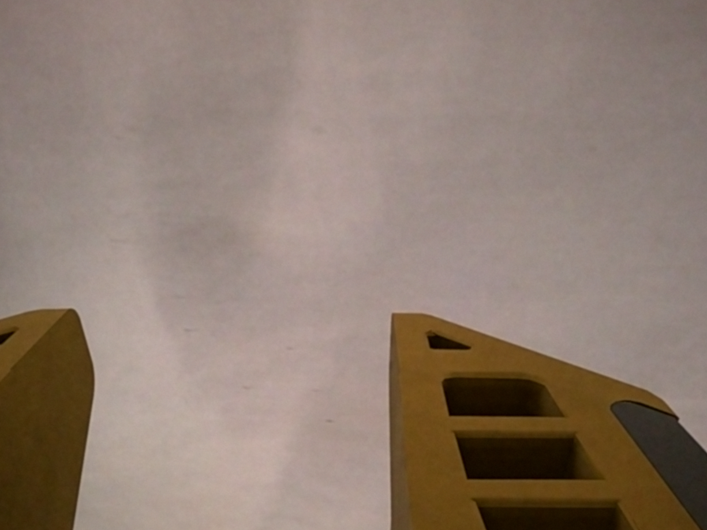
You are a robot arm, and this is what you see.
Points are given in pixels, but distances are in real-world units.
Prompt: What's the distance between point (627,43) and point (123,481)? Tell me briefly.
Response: Best guess: 0.217 m.

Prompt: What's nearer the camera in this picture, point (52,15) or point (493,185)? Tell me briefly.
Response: Point (52,15) is nearer.

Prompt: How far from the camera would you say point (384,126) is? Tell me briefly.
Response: I'd estimate 0.155 m.

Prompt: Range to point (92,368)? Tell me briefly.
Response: Maybe 0.110 m.

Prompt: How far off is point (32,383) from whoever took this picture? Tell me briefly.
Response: The camera is 0.088 m from point (32,383).

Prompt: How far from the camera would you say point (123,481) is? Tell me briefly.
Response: It's 0.275 m away.

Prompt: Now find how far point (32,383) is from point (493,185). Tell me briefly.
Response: They're about 0.107 m apart.

